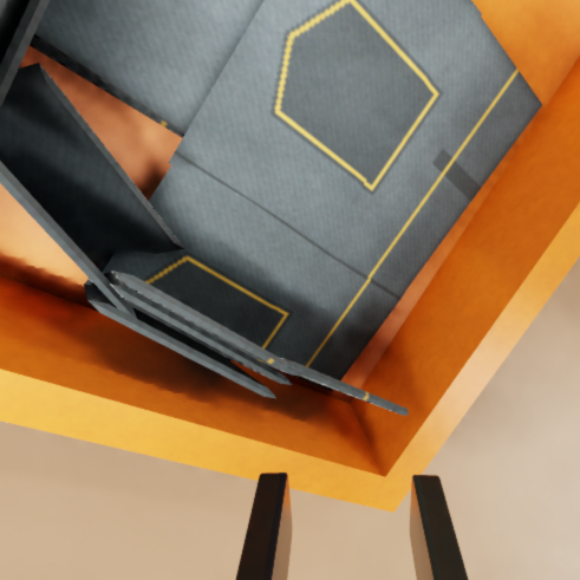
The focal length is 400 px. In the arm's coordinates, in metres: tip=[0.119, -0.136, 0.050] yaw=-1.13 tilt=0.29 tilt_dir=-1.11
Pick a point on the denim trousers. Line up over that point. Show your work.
Denim trousers: pixel (323, 147)
Spot straight below the gripper: (278, 302)
Error right in the image ≈ 0.027 m
Error up in the image ≈ 0.083 m
Image right, in the arm's axes = (cos(yaw), sin(yaw)) = (cos(-1.13), sin(-1.13)) = (0.427, -0.904)
Image up, in the arm's axes = (-sin(yaw), cos(yaw)) = (0.904, 0.427)
Move = error right × image right + error up × image up = 0.027 × (0.427, -0.904) + 0.083 × (0.904, 0.427) = (0.087, 0.011) m
Goal = tip + move = (0.119, -0.136) + (0.087, 0.011) = (0.206, -0.125) m
Distance to move = √(0.087² + 0.011²) = 0.088 m
Already lined up (within 0.02 m)? 0.088 ≥ 0.02, so no
